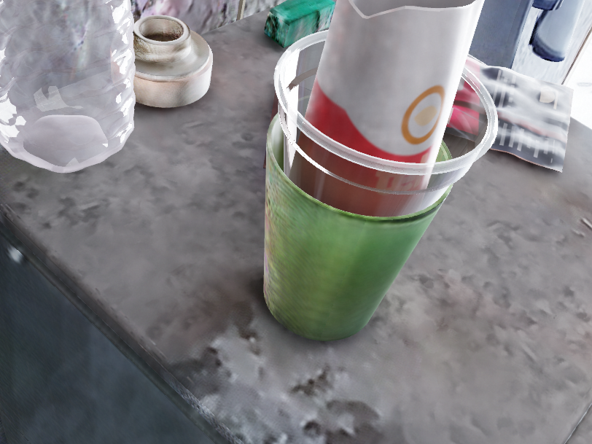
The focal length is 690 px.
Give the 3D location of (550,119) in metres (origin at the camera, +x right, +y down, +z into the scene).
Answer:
(0.153, -0.062, 0.410)

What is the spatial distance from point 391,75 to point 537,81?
0.283 meters

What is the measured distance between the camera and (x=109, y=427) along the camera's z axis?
334mm

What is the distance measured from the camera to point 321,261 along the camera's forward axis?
23.8 cm

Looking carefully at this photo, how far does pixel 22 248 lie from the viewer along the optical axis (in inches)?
11.85

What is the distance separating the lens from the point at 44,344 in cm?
34.1

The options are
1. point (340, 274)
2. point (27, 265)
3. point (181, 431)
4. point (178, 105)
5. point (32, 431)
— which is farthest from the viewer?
point (32, 431)

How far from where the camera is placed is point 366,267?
0.783 ft

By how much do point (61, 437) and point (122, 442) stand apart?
9.5cm

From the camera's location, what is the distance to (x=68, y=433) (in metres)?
0.392

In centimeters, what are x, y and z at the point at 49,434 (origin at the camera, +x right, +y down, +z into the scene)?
(-15.1, 13.0, 42.5)

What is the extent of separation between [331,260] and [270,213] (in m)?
0.028

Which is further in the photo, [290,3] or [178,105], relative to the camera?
[290,3]

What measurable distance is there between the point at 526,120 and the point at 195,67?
195 millimetres

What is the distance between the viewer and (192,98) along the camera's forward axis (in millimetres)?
366

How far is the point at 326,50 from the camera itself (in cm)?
20.6

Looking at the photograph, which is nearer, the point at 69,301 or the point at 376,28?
the point at 376,28
